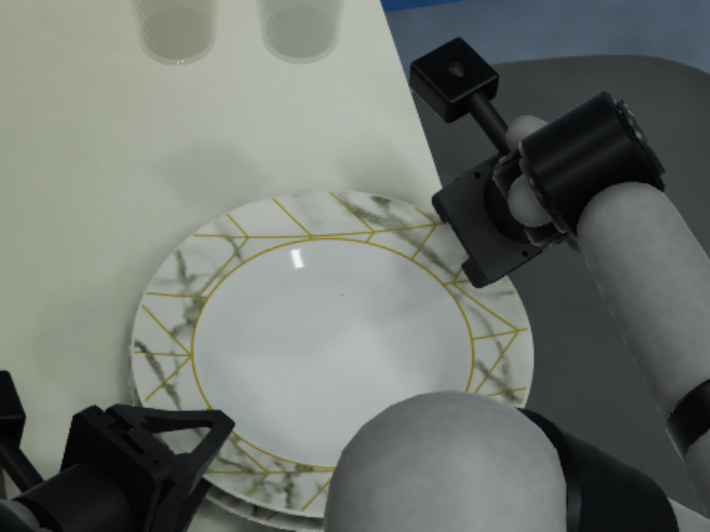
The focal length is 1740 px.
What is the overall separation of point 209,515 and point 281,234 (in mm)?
203

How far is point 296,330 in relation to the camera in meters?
1.124

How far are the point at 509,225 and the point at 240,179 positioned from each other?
23.5 cm

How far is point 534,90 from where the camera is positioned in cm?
158.0

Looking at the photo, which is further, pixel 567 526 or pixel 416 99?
pixel 416 99

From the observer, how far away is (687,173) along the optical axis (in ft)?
5.065

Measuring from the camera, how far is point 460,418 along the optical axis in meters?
0.557

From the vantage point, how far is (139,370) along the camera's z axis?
1079 millimetres

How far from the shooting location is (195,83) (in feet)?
4.159

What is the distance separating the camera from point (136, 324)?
110.0 centimetres

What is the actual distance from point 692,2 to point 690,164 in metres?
0.878

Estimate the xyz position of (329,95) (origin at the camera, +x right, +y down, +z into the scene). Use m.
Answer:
(-0.019, -0.124, 1.264)

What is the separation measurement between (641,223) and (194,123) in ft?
1.502

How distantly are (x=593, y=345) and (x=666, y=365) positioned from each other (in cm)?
58.9

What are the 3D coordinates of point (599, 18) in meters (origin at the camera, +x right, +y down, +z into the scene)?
(0.331, -0.335, 2.347)

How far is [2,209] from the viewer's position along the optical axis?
3.921ft

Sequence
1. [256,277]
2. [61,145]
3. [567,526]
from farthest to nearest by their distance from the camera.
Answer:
1. [61,145]
2. [256,277]
3. [567,526]

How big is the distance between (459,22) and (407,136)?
1124mm

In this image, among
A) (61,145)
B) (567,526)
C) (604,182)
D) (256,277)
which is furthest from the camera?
(61,145)

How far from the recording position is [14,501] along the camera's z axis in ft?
3.065

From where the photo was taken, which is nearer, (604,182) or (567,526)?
(567,526)

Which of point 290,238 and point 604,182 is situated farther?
point 290,238

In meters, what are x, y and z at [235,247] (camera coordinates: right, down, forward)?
(-0.078, -0.012, 1.149)
